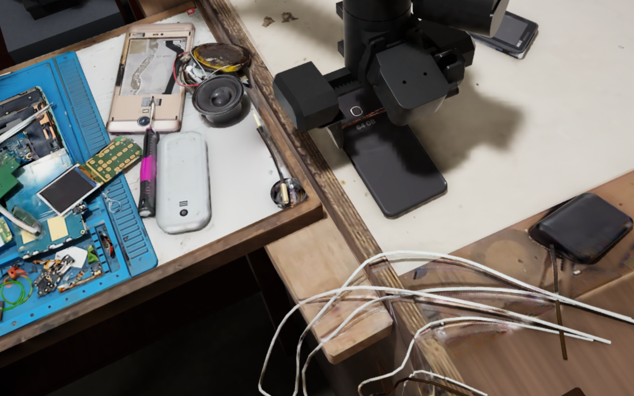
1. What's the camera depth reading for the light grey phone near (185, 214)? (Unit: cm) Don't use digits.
fifty-six centimetres
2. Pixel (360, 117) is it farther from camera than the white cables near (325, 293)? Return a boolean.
true
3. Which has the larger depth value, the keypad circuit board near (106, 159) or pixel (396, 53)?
the keypad circuit board near (106, 159)
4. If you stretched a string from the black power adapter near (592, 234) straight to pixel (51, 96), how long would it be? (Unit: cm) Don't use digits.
fifty-nine centimetres
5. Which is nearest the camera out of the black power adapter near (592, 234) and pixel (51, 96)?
the black power adapter near (592, 234)
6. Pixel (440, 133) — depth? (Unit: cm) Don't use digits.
sixty-one centimetres
